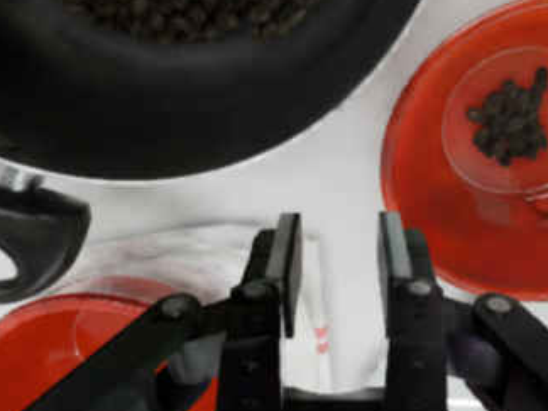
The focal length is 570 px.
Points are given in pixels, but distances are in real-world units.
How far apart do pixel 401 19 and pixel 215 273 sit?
0.212 metres

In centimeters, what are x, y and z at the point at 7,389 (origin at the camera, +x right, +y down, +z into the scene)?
(-16.0, 11.2, 38.0)

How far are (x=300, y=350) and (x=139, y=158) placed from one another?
19.6 cm

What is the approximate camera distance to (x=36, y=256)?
25.0 centimetres

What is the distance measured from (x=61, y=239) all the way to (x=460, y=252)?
0.196m

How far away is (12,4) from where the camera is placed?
29.6cm

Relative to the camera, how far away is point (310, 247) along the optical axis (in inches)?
13.90

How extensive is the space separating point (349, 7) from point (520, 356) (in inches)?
7.95

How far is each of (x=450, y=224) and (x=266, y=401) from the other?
0.753 feet

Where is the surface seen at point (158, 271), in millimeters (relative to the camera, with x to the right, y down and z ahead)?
(-71, 41, 376)

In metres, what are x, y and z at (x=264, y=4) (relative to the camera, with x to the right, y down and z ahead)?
(-0.003, -0.101, 0.283)

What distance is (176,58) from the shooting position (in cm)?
30.6

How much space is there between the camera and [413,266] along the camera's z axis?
0.512ft

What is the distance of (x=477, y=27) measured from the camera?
0.228 meters

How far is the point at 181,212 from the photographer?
360 millimetres

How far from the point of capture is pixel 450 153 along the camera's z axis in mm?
314

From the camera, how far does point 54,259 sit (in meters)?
0.252

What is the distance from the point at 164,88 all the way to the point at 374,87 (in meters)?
0.111
